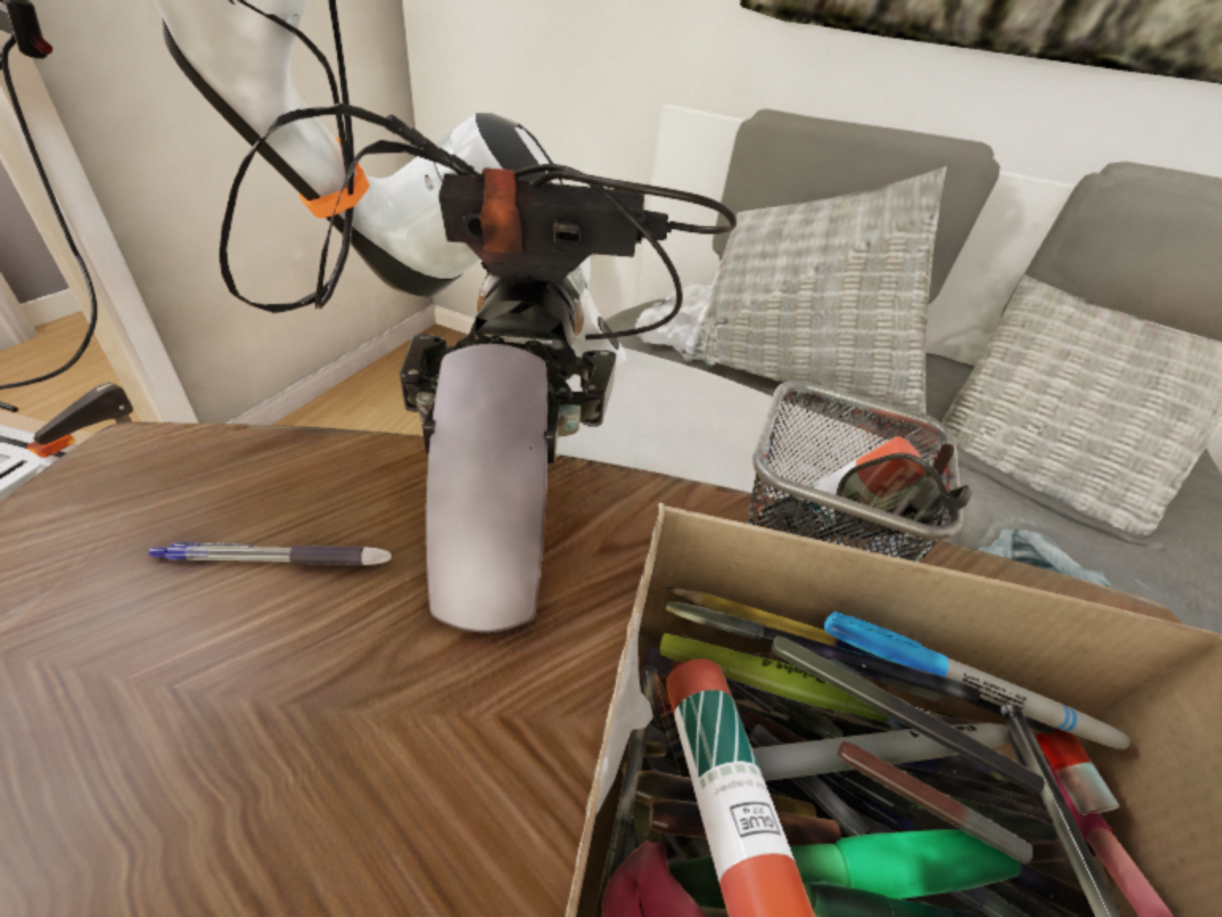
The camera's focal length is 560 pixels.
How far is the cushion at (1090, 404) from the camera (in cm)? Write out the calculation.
Real span ≈ 42.7 cm
Opposite edges: (1046, 493), (1134, 317)
Apparent span = √((1134 − 1046)² + (493 − 317)²) = 197 px
Distance = focal length × real span ÷ apparent span = 560 × 42.7 ÷ 197 = 121.4 cm
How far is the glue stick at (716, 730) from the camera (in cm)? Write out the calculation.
Real span ≈ 7.5 cm
Opposite edges: (696, 659), (752, 856)
Apparent span = √((752 − 696)² + (856 − 659)²) = 205 px
Distance = focal length × real span ÷ apparent span = 560 × 7.5 ÷ 205 = 20.5 cm
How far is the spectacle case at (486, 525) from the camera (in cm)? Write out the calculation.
Real span ≈ 16.1 cm
Opposite edges: (486, 343), (486, 632)
Apparent span = 632 − 343 = 289 px
Distance = focal length × real span ÷ apparent span = 560 × 16.1 ÷ 289 = 31.2 cm
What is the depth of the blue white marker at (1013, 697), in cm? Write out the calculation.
Real span ≈ 8.2 cm
Opposite edges: (948, 671), (1129, 744)
Apparent span = √((1129 − 948)² + (744 − 671)²) = 195 px
Distance = focal length × real span ÷ apparent span = 560 × 8.2 ÷ 195 = 23.5 cm
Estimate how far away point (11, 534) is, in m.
0.346
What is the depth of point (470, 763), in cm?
26.9
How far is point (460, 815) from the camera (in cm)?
25.2
